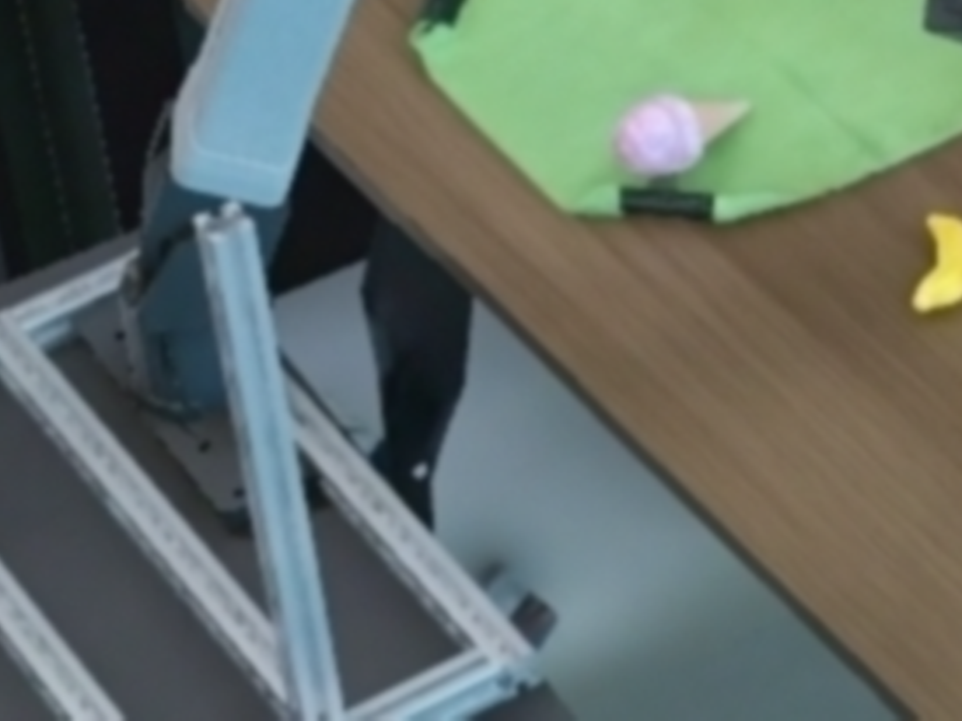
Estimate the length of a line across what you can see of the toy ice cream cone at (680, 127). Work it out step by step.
Real size ≈ 3.7 cm
Edge pixels: (680, 98), (680, 171)
Size in the image = 171 − 98 = 73 px
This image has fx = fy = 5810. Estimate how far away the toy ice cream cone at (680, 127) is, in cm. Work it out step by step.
Depth = focal length × real size / size in the image = 5810 × 3.7 / 73 = 294.5 cm
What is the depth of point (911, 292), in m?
2.821
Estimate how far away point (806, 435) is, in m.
2.747
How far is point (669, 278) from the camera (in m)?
2.847
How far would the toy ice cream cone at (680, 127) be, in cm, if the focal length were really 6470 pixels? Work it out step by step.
Depth = focal length × real size / size in the image = 6470 × 3.7 / 73 = 327.9 cm
